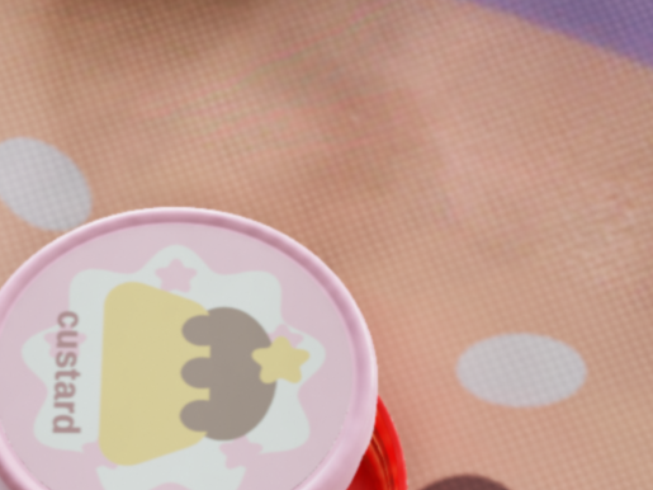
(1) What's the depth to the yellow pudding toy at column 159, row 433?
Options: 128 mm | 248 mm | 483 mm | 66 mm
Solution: 483 mm
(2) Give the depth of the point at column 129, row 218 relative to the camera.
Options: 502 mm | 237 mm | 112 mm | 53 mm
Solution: 502 mm
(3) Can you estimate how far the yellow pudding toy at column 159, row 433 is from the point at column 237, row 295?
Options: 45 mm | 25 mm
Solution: 25 mm
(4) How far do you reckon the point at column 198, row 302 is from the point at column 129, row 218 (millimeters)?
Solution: 17 mm
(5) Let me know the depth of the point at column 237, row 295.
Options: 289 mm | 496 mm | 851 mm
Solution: 496 mm
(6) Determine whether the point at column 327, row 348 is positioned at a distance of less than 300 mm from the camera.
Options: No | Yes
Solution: No
